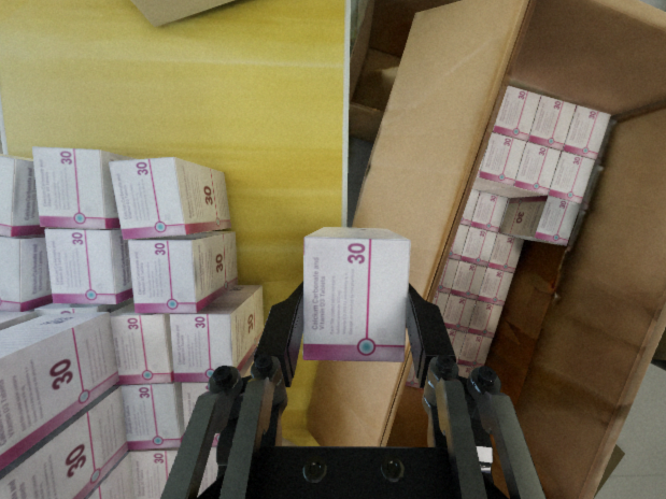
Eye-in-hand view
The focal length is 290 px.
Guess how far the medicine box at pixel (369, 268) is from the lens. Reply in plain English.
The medicine box at pixel (369, 268) appears at a camera distance of 14 centimeters.

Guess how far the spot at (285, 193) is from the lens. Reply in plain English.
The spot at (285, 193) appears at a camera distance of 33 centimeters.

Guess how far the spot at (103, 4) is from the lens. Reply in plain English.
The spot at (103, 4) appears at a camera distance of 31 centimeters.

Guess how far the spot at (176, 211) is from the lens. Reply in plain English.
The spot at (176, 211) appears at a camera distance of 24 centimeters.

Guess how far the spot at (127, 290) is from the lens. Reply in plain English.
The spot at (127, 290) appears at a camera distance of 27 centimeters.

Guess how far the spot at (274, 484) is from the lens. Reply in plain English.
The spot at (274, 484) appears at a camera distance of 7 centimeters.

